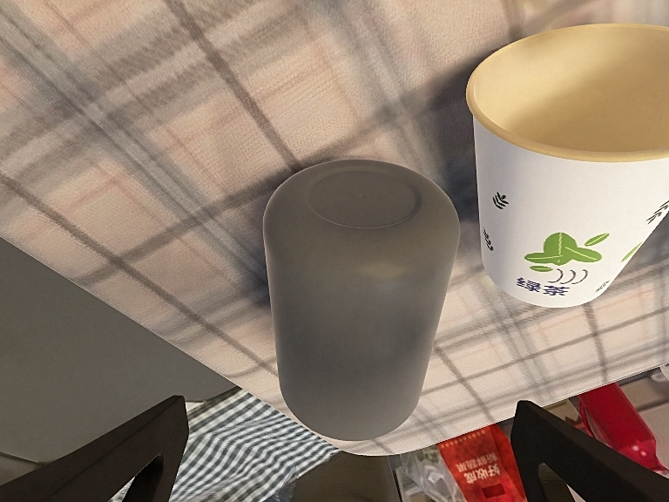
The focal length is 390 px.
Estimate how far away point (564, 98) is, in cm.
15.0
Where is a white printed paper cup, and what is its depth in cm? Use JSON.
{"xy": [571, 132], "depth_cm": 15.8}
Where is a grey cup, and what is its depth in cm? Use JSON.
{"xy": [345, 300], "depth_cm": 11.7}
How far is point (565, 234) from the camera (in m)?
0.122
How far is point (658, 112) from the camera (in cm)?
13.3
